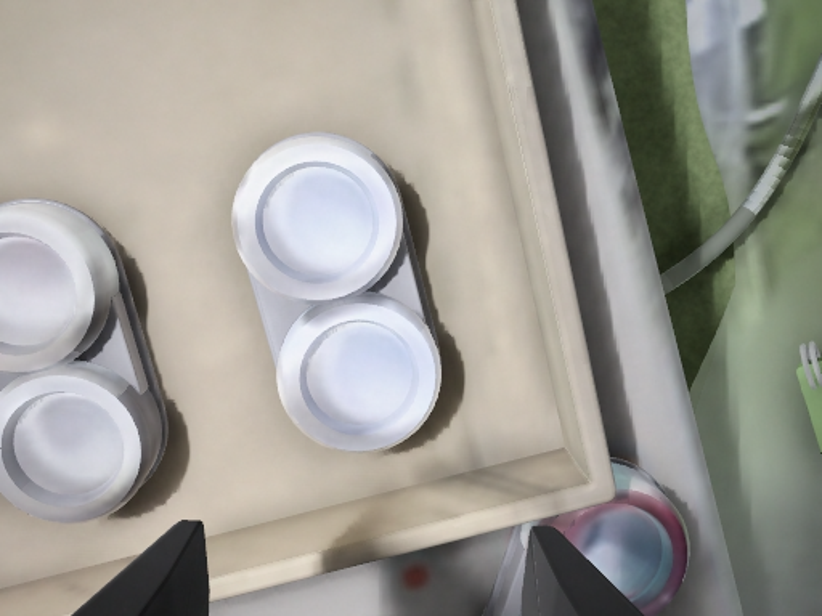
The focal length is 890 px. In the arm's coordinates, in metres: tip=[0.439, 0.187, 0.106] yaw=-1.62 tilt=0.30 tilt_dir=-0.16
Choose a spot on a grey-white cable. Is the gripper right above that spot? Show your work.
Grey-white cable: at (808, 116)
Spot straight below the gripper: (363, 451)
Offset right in the image ~ 0.138 m
Offset up in the image ~ 0.065 m
Image right, in the arm's axes = (cos(yaw), sin(yaw)) = (cos(-1.62), sin(-1.62)) = (-0.049, -0.999)
Image up, in the arm's axes = (-sin(yaw), cos(yaw)) = (0.999, -0.049)
Move = offset right * image right + offset up * image up = 0.138 * (-0.049, -0.999) + 0.065 * (0.999, -0.049) = (0.058, -0.141) m
Target = tip + move = (0.439, 0.187) + (0.058, -0.141) = (0.497, 0.046) m
Distance to move = sqrt(0.058**2 + (-0.141)**2) = 0.152 m
Lined up (within 0.02 m)? 0.152 >= 0.02, so no
